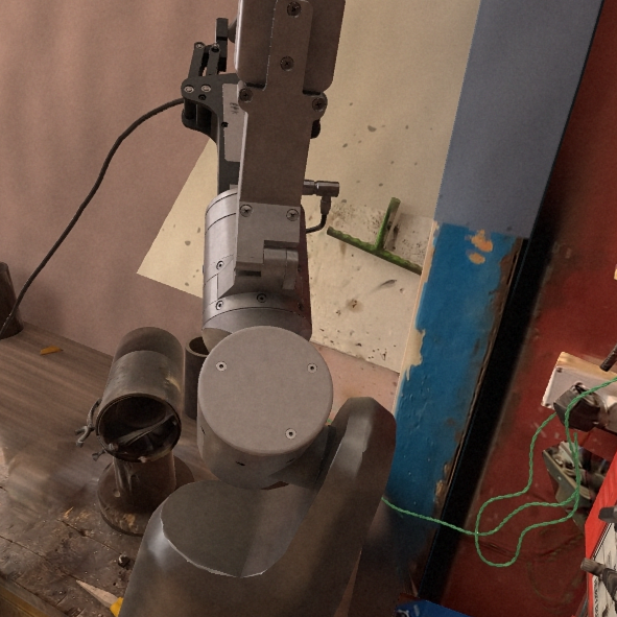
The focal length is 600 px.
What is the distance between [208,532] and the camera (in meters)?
0.293

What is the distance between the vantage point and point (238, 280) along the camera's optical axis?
279 millimetres

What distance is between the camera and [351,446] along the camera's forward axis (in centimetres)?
26.0

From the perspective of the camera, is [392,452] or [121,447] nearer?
[392,452]

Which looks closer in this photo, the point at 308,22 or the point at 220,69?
the point at 308,22

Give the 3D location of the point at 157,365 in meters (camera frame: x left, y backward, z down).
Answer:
(0.224, -0.887, 0.085)

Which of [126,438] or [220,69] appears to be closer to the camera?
[220,69]

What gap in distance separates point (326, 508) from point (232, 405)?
62 millimetres

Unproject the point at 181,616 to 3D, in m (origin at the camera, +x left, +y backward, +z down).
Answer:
(0.058, -0.275, 0.141)

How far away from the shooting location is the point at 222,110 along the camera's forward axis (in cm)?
36.0

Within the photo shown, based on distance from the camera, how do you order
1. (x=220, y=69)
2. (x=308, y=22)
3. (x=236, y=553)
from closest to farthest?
(x=308, y=22) → (x=236, y=553) → (x=220, y=69)

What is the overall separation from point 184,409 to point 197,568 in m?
0.956

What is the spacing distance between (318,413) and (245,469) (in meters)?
0.045

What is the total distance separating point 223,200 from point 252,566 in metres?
0.182

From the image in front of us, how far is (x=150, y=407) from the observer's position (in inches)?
36.93

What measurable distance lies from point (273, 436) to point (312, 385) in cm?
2.8

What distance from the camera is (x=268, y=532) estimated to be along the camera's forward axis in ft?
0.977

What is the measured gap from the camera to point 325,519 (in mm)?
260

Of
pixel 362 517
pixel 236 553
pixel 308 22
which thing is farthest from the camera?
pixel 236 553

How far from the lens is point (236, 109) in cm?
36.2

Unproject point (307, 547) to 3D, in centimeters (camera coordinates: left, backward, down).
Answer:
(0.0, -26.4, 10.5)

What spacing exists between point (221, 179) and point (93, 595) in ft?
2.305

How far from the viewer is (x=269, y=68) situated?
0.809 feet
